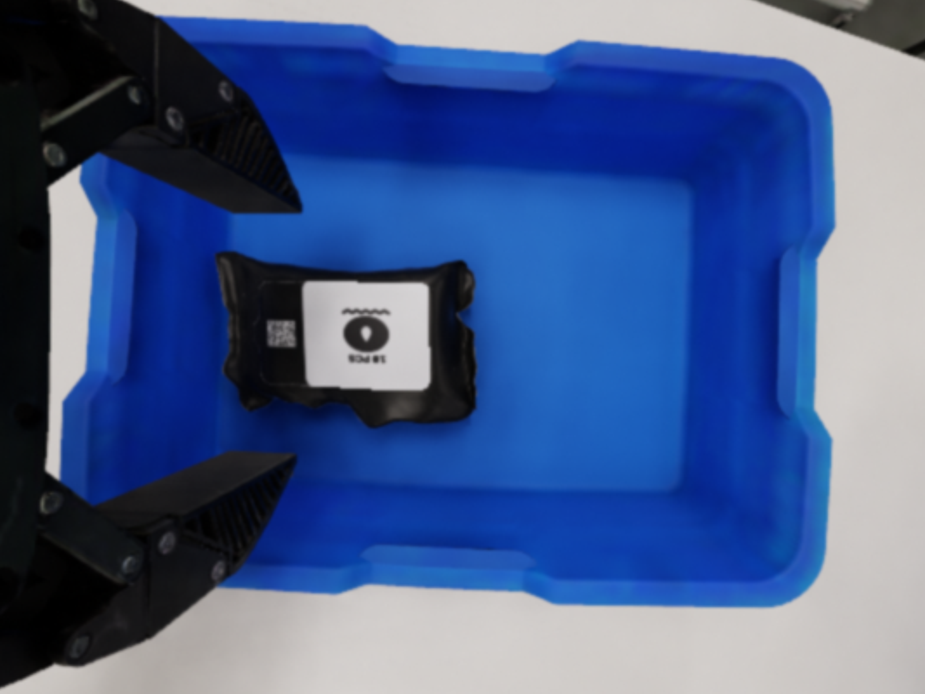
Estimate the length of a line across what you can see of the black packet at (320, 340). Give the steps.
Real size ≈ 12.9 cm
Edges: (229, 337), (475, 346)
Apparent size = √((475 − 229)² + (346 − 337)²) = 246 px
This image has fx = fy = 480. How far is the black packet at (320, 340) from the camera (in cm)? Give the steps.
Depth = focal length × real size ÷ apparent size = 480 × 12.9 ÷ 246 = 25.2 cm
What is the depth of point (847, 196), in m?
0.291
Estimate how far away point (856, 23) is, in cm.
109.0
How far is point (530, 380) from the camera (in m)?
0.279
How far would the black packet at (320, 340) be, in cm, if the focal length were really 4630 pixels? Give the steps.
Depth = focal length × real size ÷ apparent size = 4630 × 12.9 ÷ 246 = 242.8 cm
